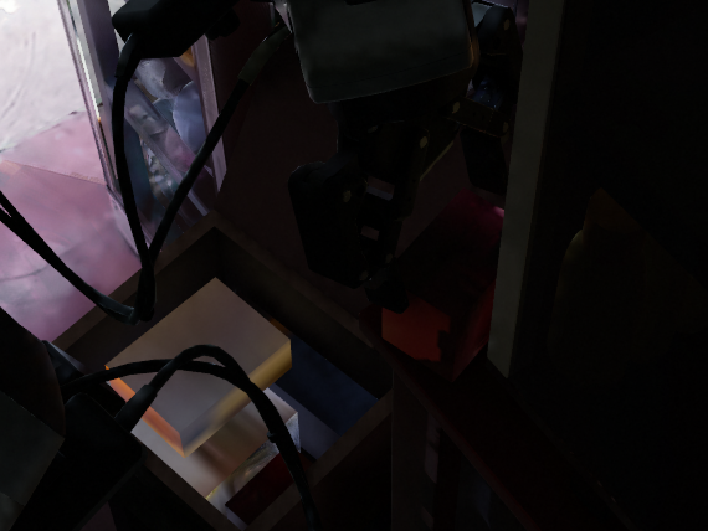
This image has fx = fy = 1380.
What is the Euclidean distance between the spot at pixel (549, 19) and the spot at pixel (367, 45), in centimetres? -> 7.0 centimeters
What is the Euclidean distance between the spot at pixel (499, 362) and the spot at pixel (0, 338), in centimetres? -> 30.8 centimeters
What is the Euclidean distance between the spot at pixel (122, 329) and the spot at pixel (263, 164), in centimetres? -> 18.7 centimeters
Identify whichever of the spot at pixel (367, 45) and the spot at pixel (142, 312) lies farther from the camera. -> the spot at pixel (142, 312)
Which of the spot at pixel (549, 19) and the spot at pixel (263, 164) is the camera farther from? -> the spot at pixel (263, 164)
